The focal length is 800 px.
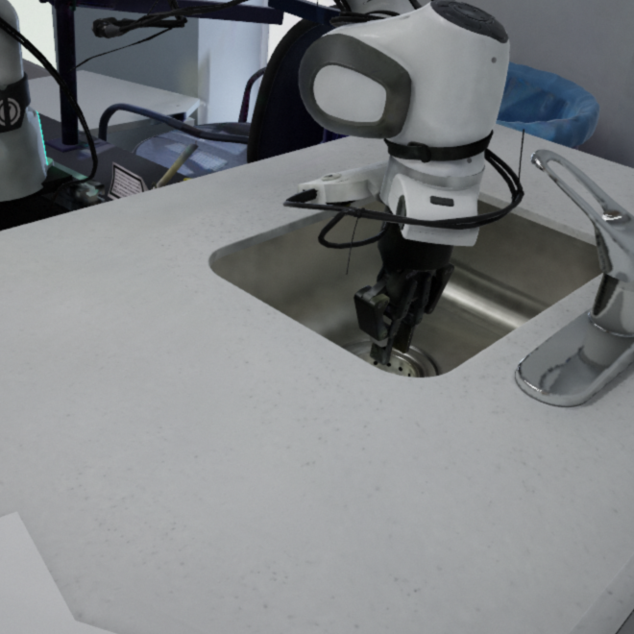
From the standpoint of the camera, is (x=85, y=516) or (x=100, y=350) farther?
(x=100, y=350)

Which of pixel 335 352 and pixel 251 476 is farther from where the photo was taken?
pixel 335 352

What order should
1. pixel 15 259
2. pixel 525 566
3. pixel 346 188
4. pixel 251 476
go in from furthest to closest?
1. pixel 346 188
2. pixel 15 259
3. pixel 251 476
4. pixel 525 566

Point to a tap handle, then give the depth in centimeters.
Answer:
(622, 240), 61.4 centimeters

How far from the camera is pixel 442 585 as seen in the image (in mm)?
437

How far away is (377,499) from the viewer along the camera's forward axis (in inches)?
19.26

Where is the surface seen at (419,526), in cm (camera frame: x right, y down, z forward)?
(6.1, 12.4, 47.3)

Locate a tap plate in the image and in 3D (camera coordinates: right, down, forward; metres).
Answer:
[573, 377], at (0.194, 0.046, 0.601)

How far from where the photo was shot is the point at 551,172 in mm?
625

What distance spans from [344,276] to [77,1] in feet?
2.139

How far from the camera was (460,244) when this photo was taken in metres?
0.686

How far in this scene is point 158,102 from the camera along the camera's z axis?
244.6 centimetres

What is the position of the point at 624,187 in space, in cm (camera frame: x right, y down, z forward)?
(38.6, -16.2, 99.9)

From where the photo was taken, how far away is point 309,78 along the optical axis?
695 millimetres

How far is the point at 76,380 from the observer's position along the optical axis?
0.565 m

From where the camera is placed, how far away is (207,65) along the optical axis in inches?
100.80

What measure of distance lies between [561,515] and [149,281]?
389 mm

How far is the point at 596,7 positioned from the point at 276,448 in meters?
1.445

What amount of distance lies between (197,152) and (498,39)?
147.5 centimetres
